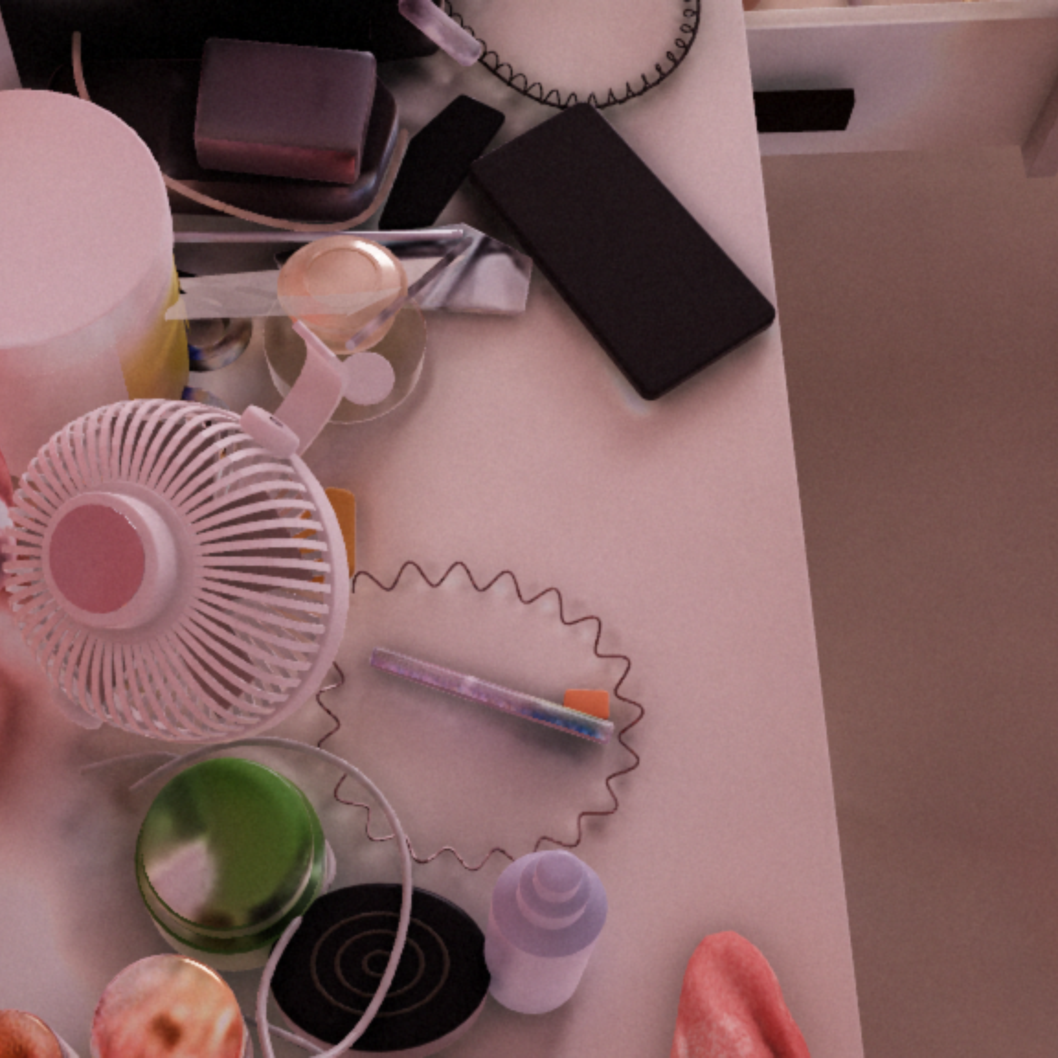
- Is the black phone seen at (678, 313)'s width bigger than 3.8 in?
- no
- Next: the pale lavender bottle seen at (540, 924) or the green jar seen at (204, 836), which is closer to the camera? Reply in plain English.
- I'd say the pale lavender bottle.
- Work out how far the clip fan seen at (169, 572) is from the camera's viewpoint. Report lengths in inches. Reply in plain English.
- 26.7 in from the camera.
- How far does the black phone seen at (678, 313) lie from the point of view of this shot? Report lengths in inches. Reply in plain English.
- 34.6 in, roughly.
